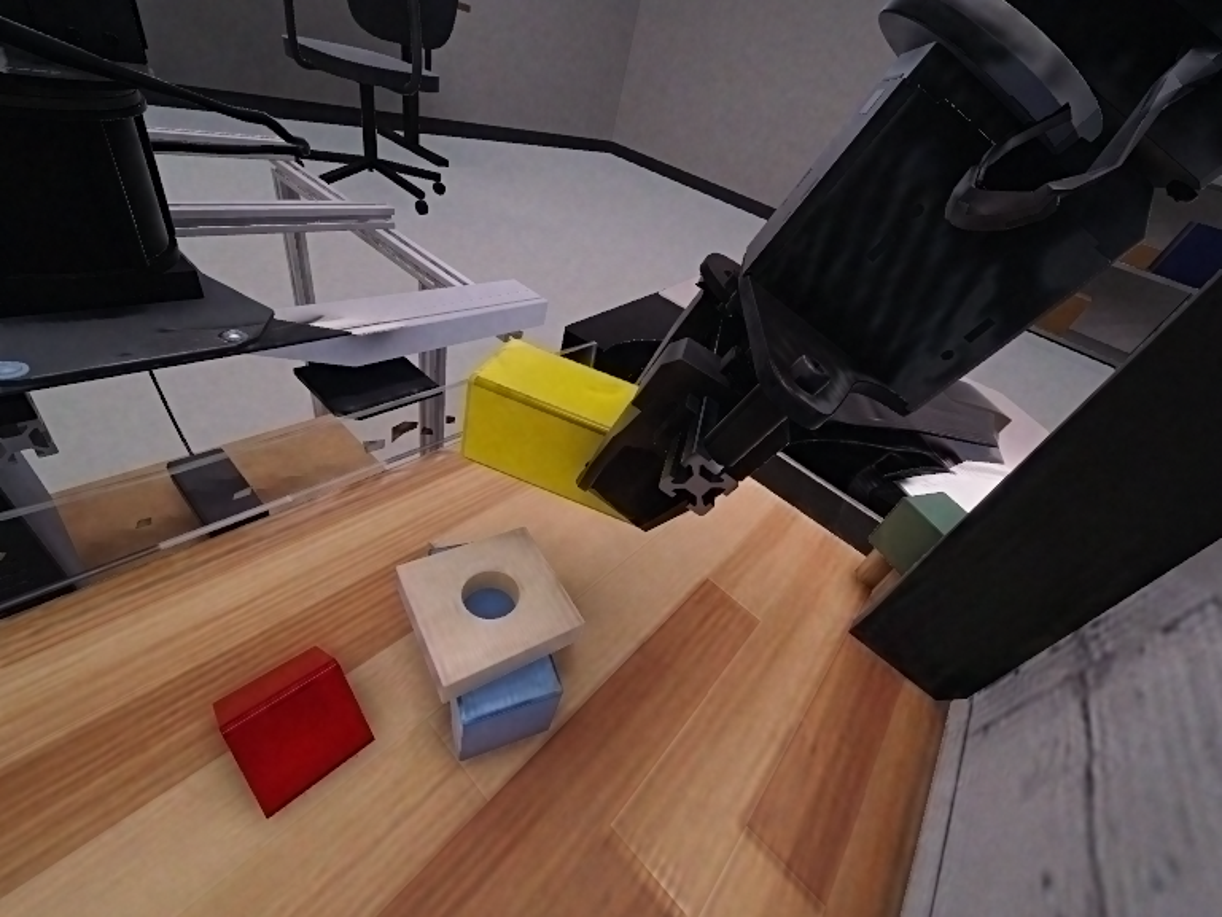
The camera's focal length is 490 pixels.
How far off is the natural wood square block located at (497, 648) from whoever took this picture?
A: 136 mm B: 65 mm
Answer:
A
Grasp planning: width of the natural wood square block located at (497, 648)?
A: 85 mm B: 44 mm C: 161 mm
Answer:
B
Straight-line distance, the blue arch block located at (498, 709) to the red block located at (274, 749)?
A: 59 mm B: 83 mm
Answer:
A
